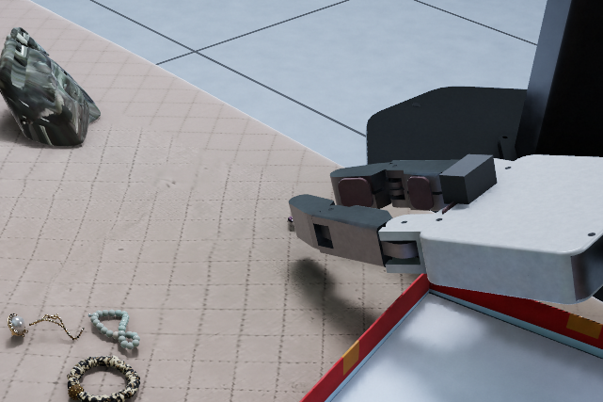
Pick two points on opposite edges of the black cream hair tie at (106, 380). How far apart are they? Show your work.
Real span ≈ 5.6 cm
Opposite edges: (67, 383), (140, 379)
Span in pixels = √((140 − 67)² + (383 − 379)²) = 73 px
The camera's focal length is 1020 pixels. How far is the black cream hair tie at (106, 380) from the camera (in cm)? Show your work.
Depth = focal length × real span / span in pixels = 1020 × 5.6 / 73 = 78.2 cm
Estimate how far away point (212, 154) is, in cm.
107.9
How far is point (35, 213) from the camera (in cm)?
99.5
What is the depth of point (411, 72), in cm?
214.6
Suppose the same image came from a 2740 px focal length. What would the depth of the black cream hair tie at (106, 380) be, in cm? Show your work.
Depth = focal length × real span / span in pixels = 2740 × 5.6 / 73 = 210.2 cm
